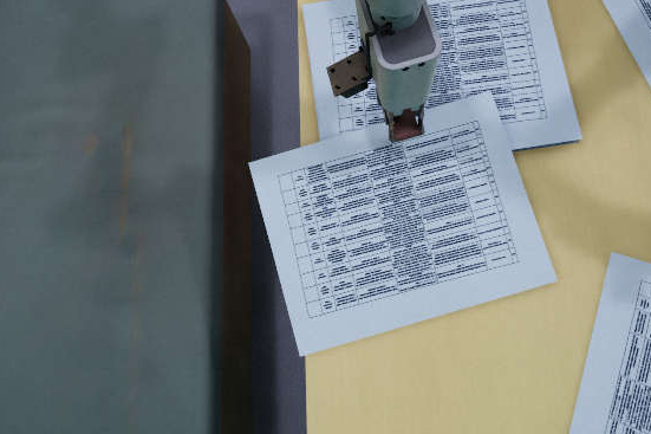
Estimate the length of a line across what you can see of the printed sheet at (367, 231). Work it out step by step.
Real span ≈ 27.9 cm
Endpoints: (274, 259), (523, 186)
Span in pixels = √((523 − 274)² + (259 − 186)²) = 259 px
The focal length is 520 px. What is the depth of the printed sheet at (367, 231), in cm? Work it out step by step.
Depth = focal length × real span / span in pixels = 520 × 27.9 / 259 = 56.0 cm
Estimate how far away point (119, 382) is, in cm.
84.2
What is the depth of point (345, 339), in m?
0.55
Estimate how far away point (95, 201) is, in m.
0.91
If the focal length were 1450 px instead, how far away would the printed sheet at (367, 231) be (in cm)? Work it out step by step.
Depth = focal length × real span / span in pixels = 1450 × 27.9 / 259 = 156.2 cm
